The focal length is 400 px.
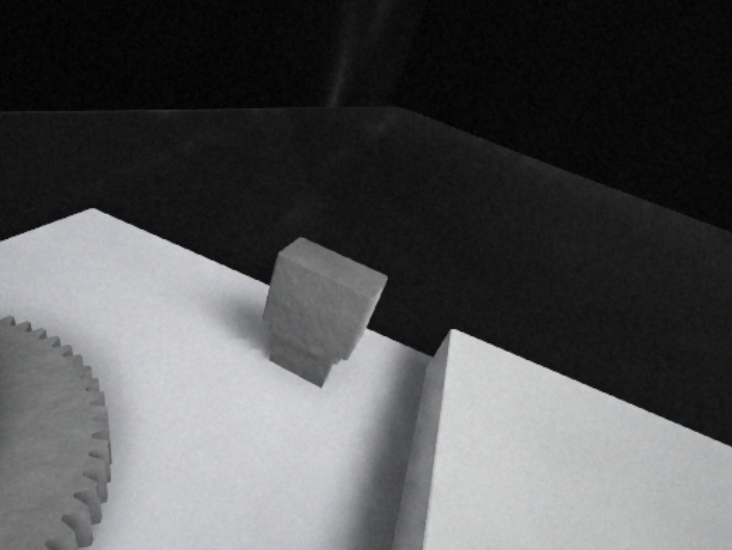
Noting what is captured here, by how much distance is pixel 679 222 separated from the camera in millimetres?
465

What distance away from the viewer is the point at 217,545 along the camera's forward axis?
5.4cm

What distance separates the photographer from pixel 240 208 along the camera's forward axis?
0.169 m

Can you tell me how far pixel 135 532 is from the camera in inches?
2.01

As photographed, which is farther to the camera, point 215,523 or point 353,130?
point 353,130

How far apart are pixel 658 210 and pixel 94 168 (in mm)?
533

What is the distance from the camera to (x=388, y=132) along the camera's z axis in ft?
1.345

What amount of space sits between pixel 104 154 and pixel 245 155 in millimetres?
75

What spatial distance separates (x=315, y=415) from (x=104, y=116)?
21.7cm

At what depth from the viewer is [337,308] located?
76 mm

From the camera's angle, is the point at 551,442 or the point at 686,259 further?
the point at 686,259

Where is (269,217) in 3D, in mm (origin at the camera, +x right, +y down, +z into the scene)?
(-43, -24, 171)

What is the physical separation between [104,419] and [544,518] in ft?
0.232

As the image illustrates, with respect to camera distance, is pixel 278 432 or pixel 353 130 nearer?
pixel 278 432

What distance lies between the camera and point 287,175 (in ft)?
0.730

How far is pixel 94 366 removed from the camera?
0.072 m

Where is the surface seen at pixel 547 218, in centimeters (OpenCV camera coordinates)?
(12.3, -3.7, 31.6)
